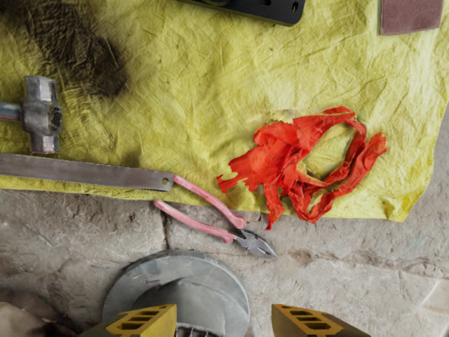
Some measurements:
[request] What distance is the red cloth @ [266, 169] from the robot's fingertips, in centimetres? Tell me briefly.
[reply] Approximately 19.6 cm.
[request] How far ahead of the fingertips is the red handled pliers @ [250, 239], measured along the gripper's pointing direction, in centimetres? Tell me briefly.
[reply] 20.5 cm forward.
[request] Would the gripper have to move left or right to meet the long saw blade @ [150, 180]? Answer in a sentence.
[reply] The answer is left.
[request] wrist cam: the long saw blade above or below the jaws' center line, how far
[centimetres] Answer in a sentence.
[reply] Jog 7.5 cm up.
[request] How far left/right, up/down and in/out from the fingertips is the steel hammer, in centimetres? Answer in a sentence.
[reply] Travel 20.5 cm left, 15.8 cm up and 10.8 cm forward.
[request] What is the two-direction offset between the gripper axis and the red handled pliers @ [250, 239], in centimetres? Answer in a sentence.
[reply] To line the gripper up with the red handled pliers @ [250, 239] in its own frame, it should move 4.0 cm right and 2.0 cm down.
